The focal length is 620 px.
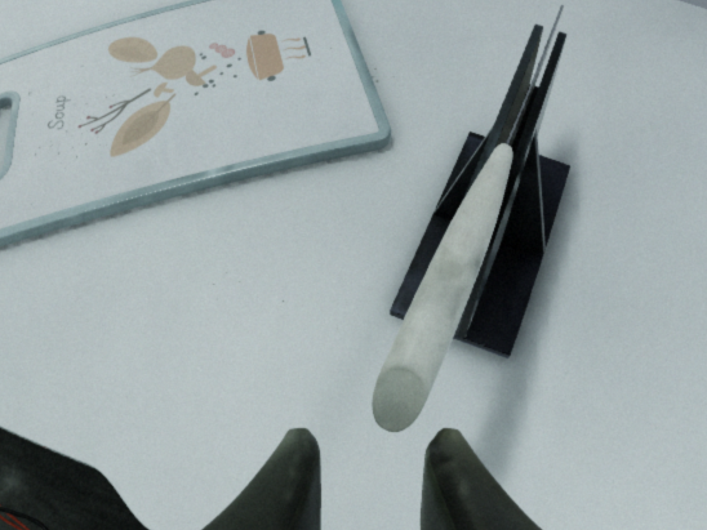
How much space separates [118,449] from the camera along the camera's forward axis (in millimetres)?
348

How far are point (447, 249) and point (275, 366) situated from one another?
0.175m

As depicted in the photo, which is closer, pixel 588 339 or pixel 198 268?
pixel 588 339

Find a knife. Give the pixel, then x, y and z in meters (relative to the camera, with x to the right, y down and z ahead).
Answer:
[425, 360], at (0.024, 0.032, 0.207)

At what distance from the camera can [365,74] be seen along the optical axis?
474mm

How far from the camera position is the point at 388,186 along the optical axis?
433 mm

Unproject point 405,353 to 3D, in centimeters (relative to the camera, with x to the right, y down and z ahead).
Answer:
(1.8, 3.0, 20.8)

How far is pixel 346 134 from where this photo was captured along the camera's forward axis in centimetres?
44.4

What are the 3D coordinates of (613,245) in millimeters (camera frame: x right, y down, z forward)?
(178, -15, 403)

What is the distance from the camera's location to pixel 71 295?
0.402 meters

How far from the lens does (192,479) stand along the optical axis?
0.339 m

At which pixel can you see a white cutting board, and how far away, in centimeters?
(120, 151), 44.8 centimeters

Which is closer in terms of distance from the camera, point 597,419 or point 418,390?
point 418,390

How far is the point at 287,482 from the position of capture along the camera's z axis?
91mm

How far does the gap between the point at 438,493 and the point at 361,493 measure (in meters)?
0.260

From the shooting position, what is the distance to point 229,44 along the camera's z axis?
1.646ft

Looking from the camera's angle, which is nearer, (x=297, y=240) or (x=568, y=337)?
(x=568, y=337)

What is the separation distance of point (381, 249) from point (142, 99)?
0.236 metres

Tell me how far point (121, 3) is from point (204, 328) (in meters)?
0.380
